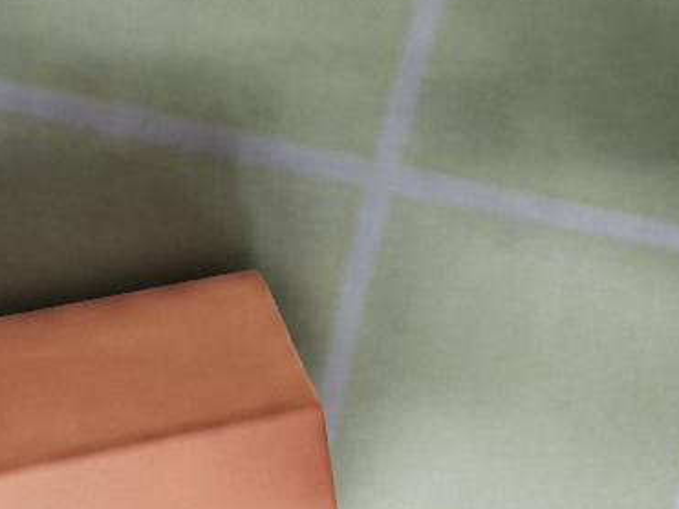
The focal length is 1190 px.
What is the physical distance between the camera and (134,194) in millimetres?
120

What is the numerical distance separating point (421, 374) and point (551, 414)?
0.056 ft

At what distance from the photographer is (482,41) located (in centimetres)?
12.1

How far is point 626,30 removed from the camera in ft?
0.406

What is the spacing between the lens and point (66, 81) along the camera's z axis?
0.378 ft

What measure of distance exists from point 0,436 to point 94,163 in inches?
1.36

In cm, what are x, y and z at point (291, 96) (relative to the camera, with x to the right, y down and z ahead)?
(-0.4, -1.6, 11.9)

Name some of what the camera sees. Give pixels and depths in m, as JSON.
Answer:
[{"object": "orange cube", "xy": [96, 497], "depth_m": 0.088}]

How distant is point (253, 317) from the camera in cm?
10.9

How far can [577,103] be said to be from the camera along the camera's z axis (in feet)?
0.411

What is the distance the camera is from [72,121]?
11.7 centimetres

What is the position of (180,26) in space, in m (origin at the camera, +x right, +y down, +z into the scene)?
(-0.015, -0.021, 0.115)

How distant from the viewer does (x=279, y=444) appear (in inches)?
3.53
